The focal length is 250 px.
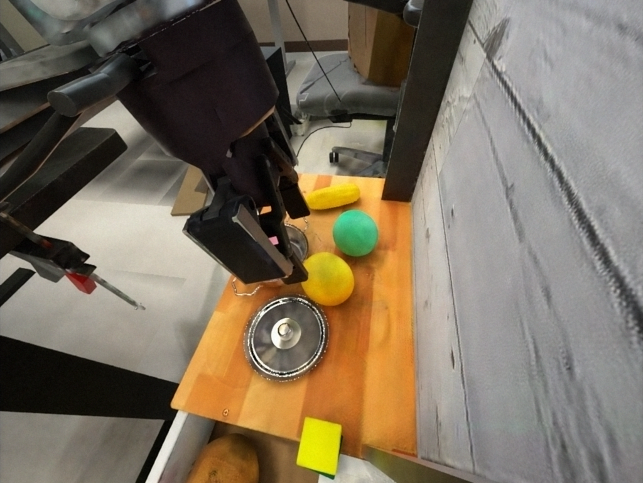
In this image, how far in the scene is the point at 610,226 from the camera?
0.072m

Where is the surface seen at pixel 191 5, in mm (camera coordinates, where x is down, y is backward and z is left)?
(-92, -97, 51)

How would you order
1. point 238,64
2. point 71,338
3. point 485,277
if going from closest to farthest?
point 238,64, point 485,277, point 71,338

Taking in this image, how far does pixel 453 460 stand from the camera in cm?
15.2

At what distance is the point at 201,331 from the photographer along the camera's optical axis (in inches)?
35.27

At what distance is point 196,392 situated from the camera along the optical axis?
0.265 m

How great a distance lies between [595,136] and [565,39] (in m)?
0.052

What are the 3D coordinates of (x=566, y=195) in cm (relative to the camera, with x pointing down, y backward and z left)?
(-1.7, -9.0, -8.9)

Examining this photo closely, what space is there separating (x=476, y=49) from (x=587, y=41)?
0.459ft

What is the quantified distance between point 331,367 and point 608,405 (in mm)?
233

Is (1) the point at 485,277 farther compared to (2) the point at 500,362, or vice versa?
(1) the point at 485,277

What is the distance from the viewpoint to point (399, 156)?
1.163 ft

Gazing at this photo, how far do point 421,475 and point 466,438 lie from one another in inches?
3.41

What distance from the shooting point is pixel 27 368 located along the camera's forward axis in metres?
0.360

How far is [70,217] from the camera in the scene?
4.353 ft

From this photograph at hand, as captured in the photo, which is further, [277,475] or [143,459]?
[143,459]

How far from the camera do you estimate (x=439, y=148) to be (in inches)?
10.74
